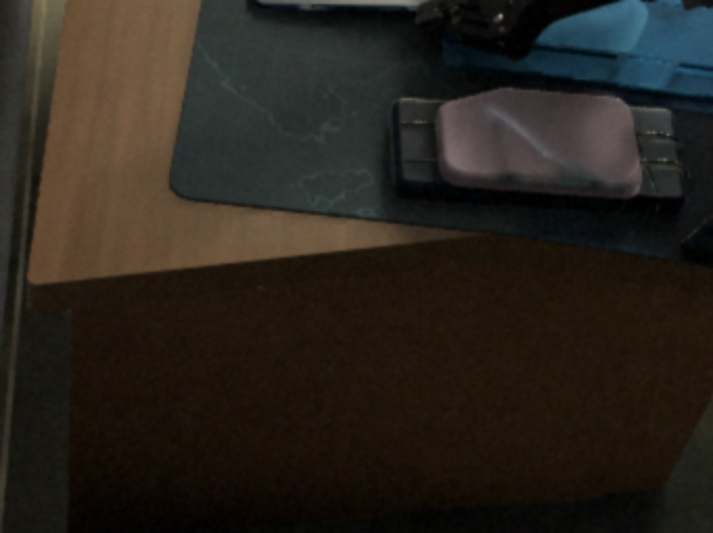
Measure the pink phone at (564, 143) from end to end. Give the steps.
Real span ≈ 12.5 cm
Opposite edges: (437, 133), (637, 149)
Span in the image = sqrt((637 - 437)^2 + (149 - 133)^2) = 201 px
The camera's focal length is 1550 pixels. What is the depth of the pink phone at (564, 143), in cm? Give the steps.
Depth = focal length * real span / span in the image = 1550 * 12.5 / 201 = 96.4 cm
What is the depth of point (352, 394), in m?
1.110
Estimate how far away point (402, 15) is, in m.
1.021
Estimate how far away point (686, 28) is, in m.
1.082
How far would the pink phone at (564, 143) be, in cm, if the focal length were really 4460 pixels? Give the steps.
Depth = focal length * real span / span in the image = 4460 * 12.5 / 201 = 277.4 cm
